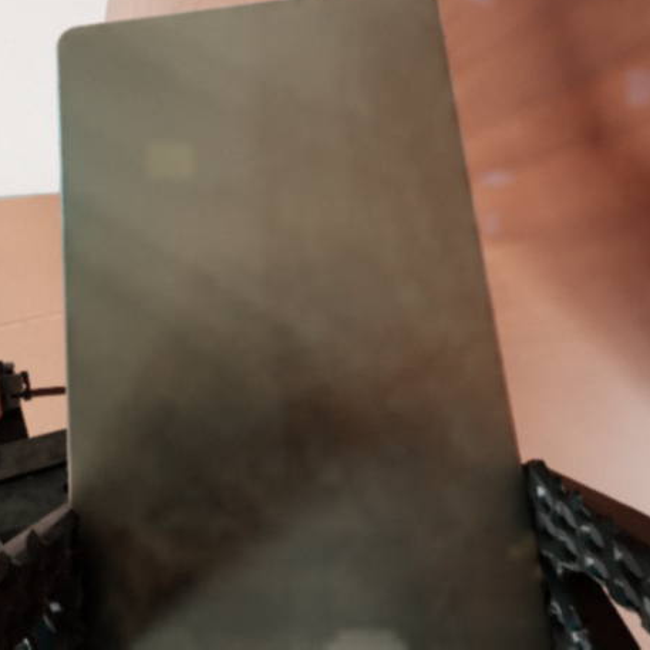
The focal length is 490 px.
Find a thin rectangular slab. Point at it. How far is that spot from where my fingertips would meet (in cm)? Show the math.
Where the fingertips would meet: pixel (298, 522), depth: about 9.0 cm
Thin rectangular slab: pixel (302, 312), depth: about 8.8 cm
Forward = object depth - fingertip depth = 8.8 - 9.0 = -0.2 cm
Right of the fingertips: about 0.1 cm
Down from the fingertips: about -3.9 cm
Total distance = sqrt(forward^2 + right^2 + down^2) = sqrt((-0.2)^2 + 0.1^2 + (-3.9)^2) = 3.9 cm
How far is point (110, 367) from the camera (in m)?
0.089
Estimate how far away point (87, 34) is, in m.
0.100
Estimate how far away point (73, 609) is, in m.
0.079
